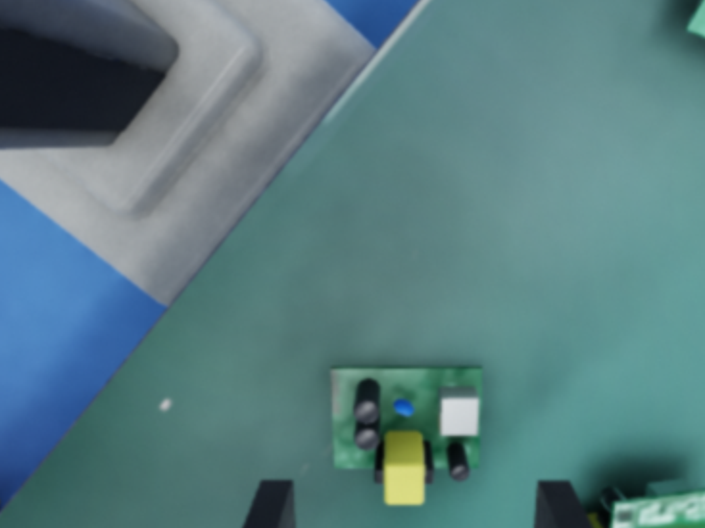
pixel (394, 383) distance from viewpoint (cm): 14.7
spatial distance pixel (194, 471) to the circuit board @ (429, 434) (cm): 8.0
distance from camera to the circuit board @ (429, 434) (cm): 15.1
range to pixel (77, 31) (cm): 40.4
